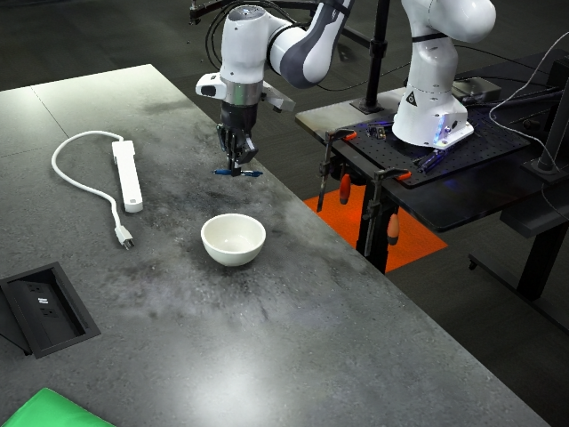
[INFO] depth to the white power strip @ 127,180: 1.53 metres
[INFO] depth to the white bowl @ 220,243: 1.40 metres
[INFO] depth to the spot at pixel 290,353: 1.18 metres
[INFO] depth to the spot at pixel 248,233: 1.40 metres
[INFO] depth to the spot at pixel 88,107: 1.85 metres
